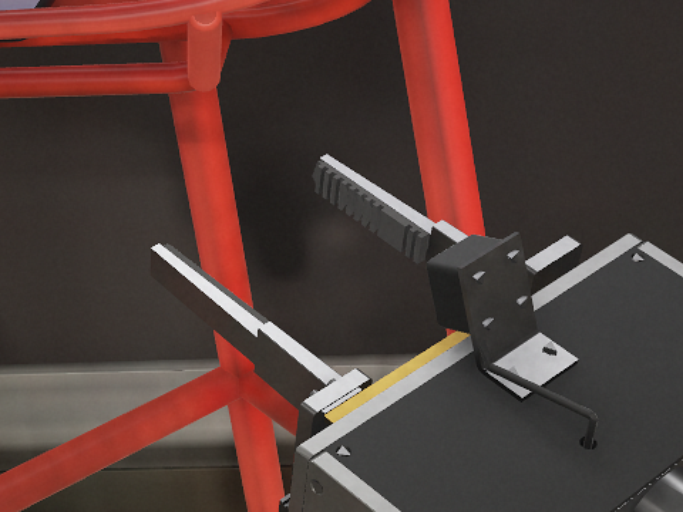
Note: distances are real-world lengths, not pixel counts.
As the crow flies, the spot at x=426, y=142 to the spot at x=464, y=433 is 0.59 m.
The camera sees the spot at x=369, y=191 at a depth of 0.67 m.
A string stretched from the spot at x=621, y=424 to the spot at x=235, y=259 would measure 0.85 m.
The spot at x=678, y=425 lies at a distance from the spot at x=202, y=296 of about 0.16 m.
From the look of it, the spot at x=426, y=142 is 1.14 m from the camera.
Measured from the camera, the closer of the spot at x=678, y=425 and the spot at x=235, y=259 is the spot at x=678, y=425.
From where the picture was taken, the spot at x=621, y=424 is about 0.57 m away.
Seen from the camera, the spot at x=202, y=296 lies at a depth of 0.63 m.
